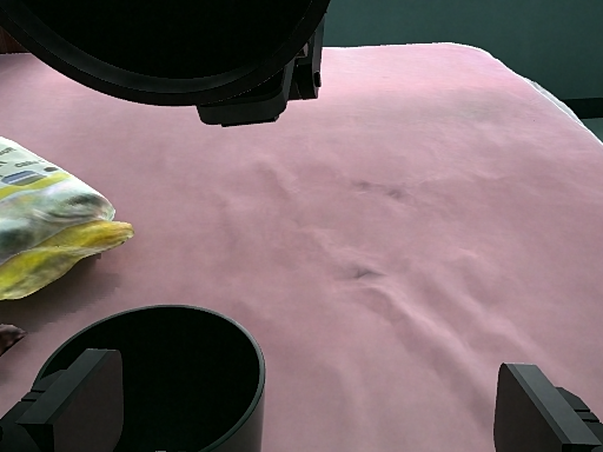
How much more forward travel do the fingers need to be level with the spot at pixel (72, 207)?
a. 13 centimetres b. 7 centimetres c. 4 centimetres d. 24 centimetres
d.
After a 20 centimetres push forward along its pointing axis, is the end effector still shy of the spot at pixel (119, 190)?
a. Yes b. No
a.
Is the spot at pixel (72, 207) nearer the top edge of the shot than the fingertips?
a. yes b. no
a.
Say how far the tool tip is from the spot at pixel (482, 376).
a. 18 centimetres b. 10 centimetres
a.
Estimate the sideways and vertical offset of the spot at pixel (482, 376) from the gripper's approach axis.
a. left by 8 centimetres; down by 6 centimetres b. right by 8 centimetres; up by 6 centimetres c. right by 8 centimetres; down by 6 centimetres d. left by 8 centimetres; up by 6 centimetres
c.
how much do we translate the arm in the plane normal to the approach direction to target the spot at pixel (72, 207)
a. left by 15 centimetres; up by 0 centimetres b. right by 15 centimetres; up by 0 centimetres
a.
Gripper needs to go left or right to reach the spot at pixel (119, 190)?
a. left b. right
a.
